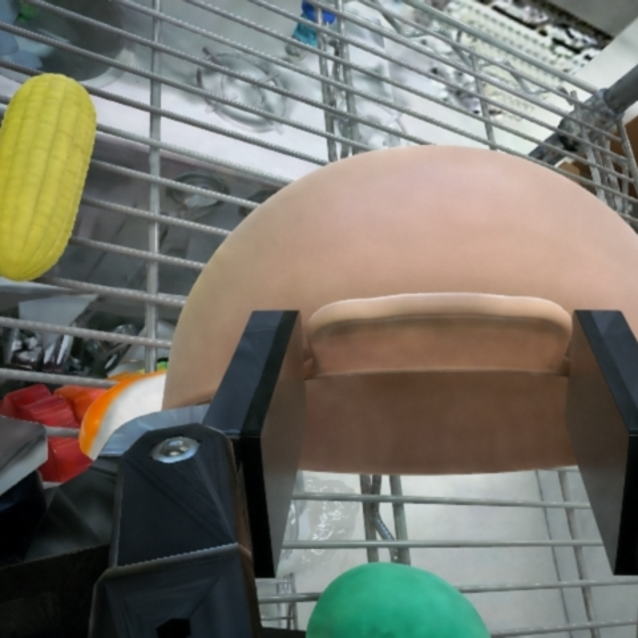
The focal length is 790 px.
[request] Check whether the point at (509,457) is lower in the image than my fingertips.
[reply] Yes.
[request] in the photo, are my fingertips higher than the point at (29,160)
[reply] No.
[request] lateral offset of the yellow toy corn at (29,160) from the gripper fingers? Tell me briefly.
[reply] 143 mm left, more or less.
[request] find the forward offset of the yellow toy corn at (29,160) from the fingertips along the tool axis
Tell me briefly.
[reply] Still 168 mm.
